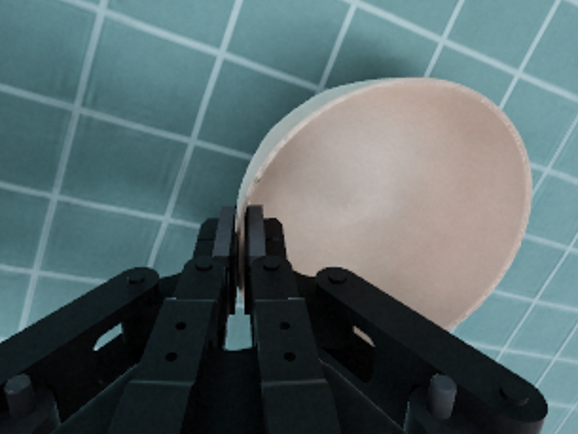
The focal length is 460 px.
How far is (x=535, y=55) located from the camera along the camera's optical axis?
0.223 m

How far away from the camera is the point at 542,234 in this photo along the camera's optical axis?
0.280 meters

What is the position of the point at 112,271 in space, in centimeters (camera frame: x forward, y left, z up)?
(21.0, 8.2, -2.3)

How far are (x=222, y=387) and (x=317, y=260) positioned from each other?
13.1 centimetres

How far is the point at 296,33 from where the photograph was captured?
183 mm

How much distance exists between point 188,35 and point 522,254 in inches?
8.93

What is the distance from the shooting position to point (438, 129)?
198 mm

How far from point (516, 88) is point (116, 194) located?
19.7 cm

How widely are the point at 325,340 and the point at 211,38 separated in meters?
0.120

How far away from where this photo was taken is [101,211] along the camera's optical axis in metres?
0.193

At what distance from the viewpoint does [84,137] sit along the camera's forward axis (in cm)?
17.6

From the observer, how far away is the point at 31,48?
156 mm

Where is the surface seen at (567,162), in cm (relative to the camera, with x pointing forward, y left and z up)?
(26.0, -15.0, 3.3)

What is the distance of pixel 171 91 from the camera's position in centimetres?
17.9

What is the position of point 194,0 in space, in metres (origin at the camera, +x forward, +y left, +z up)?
(0.165, 0.037, 0.085)

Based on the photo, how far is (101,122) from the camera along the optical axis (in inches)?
6.90
